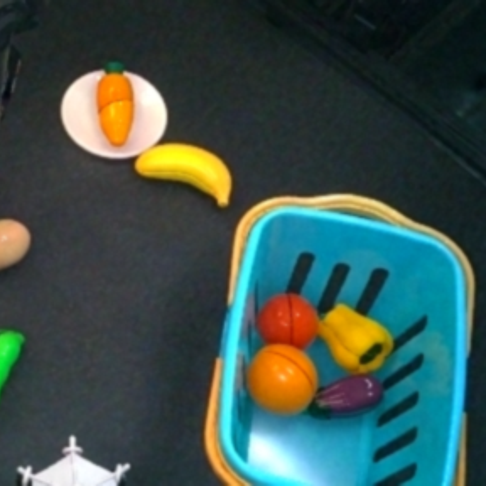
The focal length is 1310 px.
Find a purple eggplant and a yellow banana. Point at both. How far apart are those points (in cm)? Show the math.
Purple eggplant: pixel (343, 400), depth ≈ 107.7 cm
Yellow banana: pixel (157, 159), depth ≈ 118.1 cm
Difference across the image ≈ 25.3 cm
Depth difference = 118.1 − 107.7 = 10.4 cm
Straight-line distance = √(difference across the image² + depth difference²) = √(25.3² + 10.4²) = 27.4 cm
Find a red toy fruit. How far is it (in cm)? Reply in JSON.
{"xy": [275, 318], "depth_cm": 108.8}
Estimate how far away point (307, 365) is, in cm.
106.1
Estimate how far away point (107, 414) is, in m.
1.08
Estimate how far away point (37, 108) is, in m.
1.23
